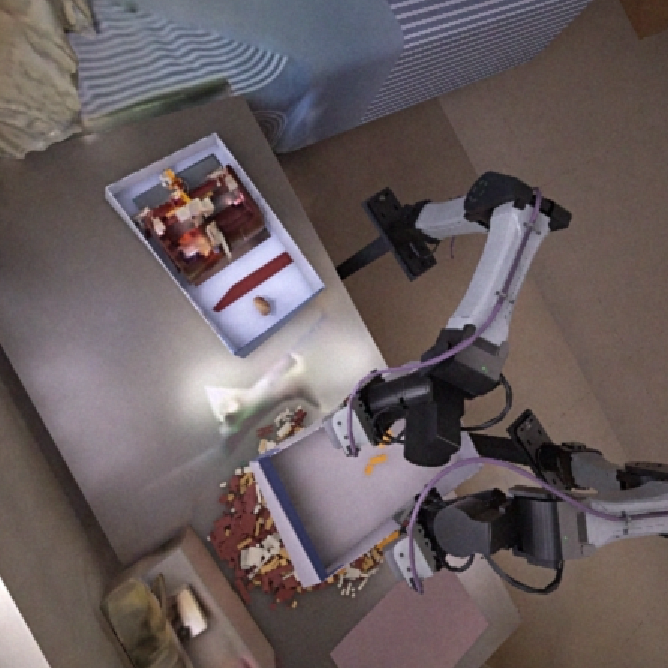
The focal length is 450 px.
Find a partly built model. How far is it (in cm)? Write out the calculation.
Position in the image: (210, 238)
Edge pixels: (164, 169), (230, 264)
Apparent size = √((230 - 164)² + (264 - 169)²) = 116 px
Physical size ≈ 20.6 cm
Distance from the camera = focal length × physical size / apparent size = 450 × 20.6 / 116 = 79.9 cm
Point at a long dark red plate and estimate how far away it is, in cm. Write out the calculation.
Position in the image: (283, 262)
Edge pixels: (212, 307), (289, 256)
Apparent size = √((289 - 212)² + (307 - 256)²) = 92 px
Physical size ≈ 18.7 cm
Distance from the camera = focal length × physical size / apparent size = 450 × 18.7 / 92 = 91.5 cm
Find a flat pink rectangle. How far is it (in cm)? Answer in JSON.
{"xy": [414, 649], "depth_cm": 88.8}
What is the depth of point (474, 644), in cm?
93.4
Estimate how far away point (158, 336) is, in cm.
82.7
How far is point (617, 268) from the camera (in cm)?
193.1
